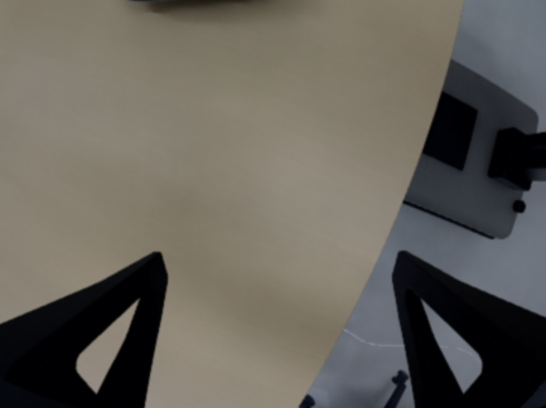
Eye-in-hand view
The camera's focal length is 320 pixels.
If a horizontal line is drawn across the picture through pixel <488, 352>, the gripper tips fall above it.
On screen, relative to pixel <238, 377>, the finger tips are higher.
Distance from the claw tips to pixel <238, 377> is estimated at 24 cm.
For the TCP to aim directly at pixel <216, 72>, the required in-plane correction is 6 cm left and 5 cm up.
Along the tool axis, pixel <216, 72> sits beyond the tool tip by 21 cm.
